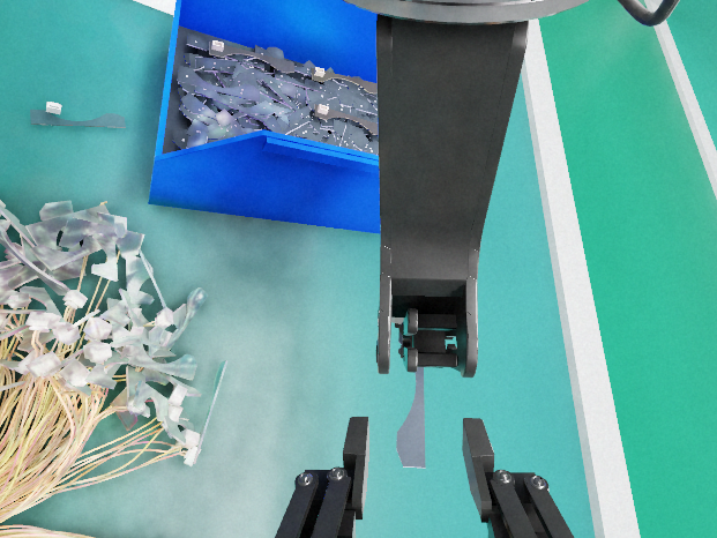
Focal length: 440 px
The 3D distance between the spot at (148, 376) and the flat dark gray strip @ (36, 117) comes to 0.163 metres.
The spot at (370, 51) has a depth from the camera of 0.310 metres.
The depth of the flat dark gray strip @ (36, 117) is 0.253 metres.
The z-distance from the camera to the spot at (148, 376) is 0.230 metres.
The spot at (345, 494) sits 0.144 metres from the camera.
